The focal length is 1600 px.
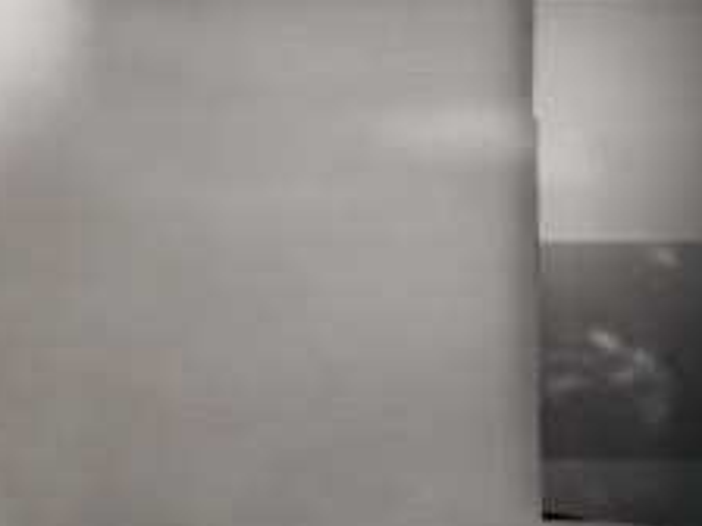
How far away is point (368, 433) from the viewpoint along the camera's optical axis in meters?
0.274

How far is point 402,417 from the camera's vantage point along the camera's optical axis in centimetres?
27.2

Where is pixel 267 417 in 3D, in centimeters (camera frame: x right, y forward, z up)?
(-1.4, 27.5, -2.6)

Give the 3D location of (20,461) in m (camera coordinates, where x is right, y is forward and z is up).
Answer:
(-0.056, 0.284, -0.034)

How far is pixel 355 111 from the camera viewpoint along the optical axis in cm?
25.6

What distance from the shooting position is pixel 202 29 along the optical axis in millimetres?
256

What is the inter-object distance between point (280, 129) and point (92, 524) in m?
0.079

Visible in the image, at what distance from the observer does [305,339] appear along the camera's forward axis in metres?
0.270

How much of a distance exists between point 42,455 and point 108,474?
1.1 cm

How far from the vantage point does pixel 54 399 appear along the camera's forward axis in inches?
10.99

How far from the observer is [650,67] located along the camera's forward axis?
0.241 m

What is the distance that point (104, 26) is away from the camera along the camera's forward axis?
0.845ft

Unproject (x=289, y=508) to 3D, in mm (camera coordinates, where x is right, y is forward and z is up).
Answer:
(-10, 280, -42)

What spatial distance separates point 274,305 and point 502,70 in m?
0.055

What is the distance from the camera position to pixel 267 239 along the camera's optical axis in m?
0.265

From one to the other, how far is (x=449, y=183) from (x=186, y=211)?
43mm
